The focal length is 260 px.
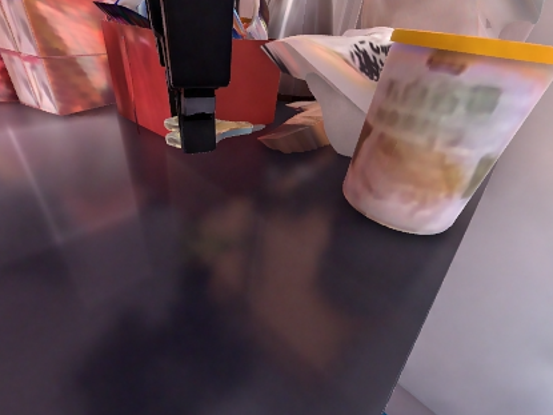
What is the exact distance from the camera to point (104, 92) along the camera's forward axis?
359 mm

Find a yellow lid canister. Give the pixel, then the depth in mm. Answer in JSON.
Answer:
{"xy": [436, 142], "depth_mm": 179}

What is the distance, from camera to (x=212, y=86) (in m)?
0.122

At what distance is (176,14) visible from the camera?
0.096 meters

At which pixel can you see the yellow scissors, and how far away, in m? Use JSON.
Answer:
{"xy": [220, 132], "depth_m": 0.182}

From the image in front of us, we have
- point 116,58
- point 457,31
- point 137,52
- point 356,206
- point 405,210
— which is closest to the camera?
point 405,210

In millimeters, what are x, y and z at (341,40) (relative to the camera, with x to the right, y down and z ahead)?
(70, -184, 293)

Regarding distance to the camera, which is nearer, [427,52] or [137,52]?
[427,52]

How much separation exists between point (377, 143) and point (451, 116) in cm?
4.7

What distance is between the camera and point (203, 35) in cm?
10.4

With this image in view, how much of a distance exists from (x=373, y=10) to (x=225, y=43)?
0.366m

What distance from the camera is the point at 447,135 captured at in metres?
0.175

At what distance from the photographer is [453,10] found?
315mm

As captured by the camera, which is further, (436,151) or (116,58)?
(116,58)

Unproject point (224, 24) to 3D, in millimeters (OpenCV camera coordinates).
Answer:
(-22, -74, 105)

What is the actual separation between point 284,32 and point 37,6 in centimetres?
35.3

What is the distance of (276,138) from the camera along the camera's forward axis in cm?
30.5

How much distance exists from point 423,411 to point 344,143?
905 millimetres

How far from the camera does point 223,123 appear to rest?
196 millimetres
